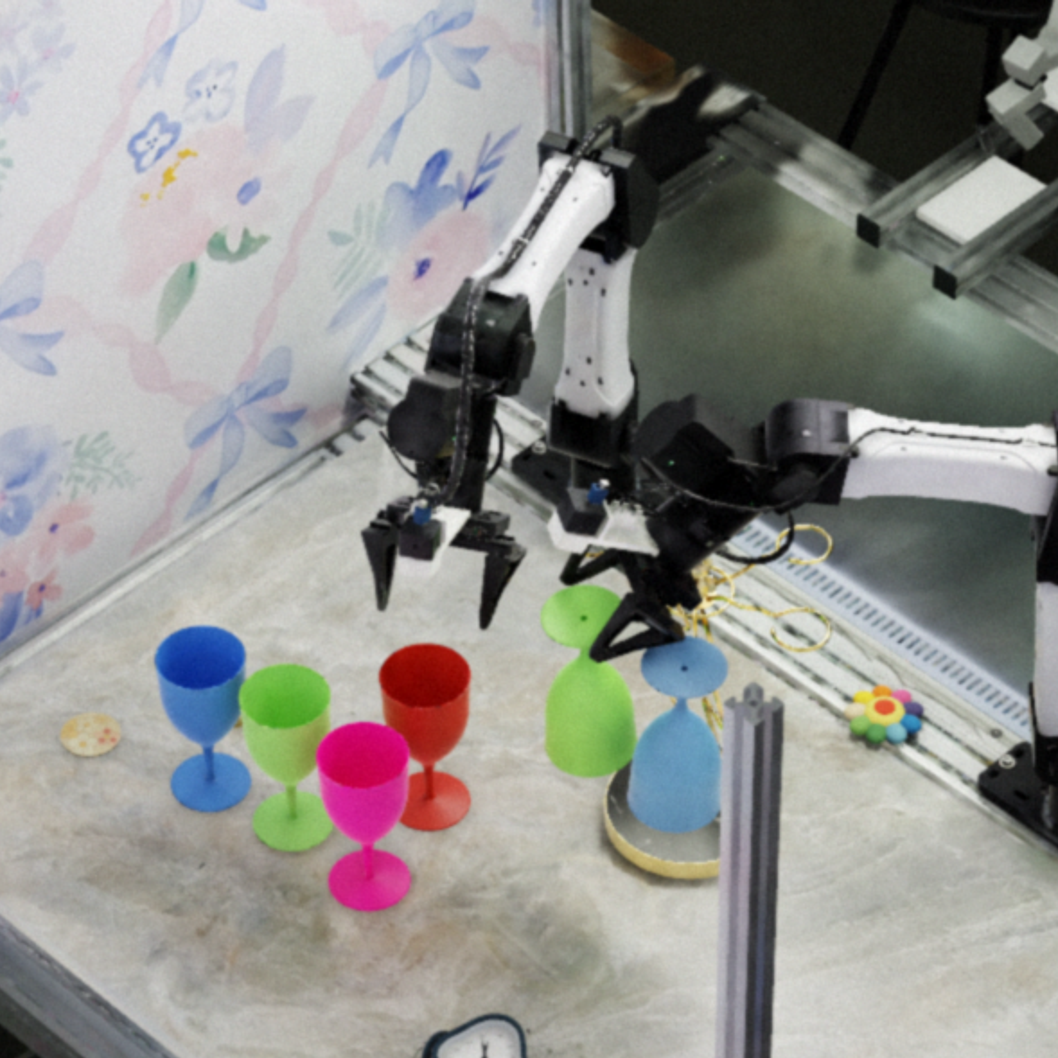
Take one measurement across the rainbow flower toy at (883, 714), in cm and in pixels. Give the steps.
Actual size ≈ 7.3 cm
Endpoints: (844, 714), (923, 714)
Apparent size = 923 - 844 = 79 px
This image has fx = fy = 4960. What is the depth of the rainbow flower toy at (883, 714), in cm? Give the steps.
Distance = focal length * actual size / apparent size = 4960 * 7.3 / 79 = 458.3 cm
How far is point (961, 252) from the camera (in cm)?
503.2
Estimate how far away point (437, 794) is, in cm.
457.6
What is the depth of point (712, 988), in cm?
440.5
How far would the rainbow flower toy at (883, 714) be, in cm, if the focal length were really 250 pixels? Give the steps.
Distance = focal length * actual size / apparent size = 250 * 7.3 / 79 = 23.1 cm
